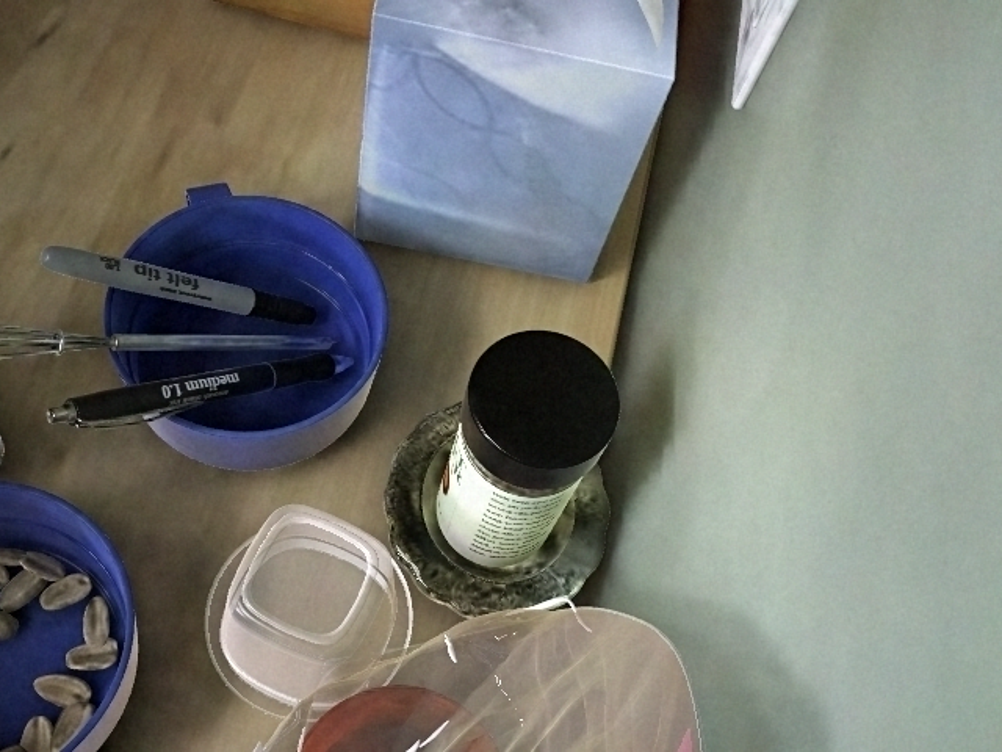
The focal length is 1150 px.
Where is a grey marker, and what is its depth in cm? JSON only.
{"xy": [243, 303], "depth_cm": 46.7}
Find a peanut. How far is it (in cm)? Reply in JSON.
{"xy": [71, 591], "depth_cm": 42.6}
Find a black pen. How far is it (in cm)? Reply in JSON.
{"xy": [218, 381], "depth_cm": 43.1}
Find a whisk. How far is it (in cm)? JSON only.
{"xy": [147, 343], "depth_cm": 43.3}
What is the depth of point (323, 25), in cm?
57.5
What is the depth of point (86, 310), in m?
0.49
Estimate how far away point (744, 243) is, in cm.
36.0
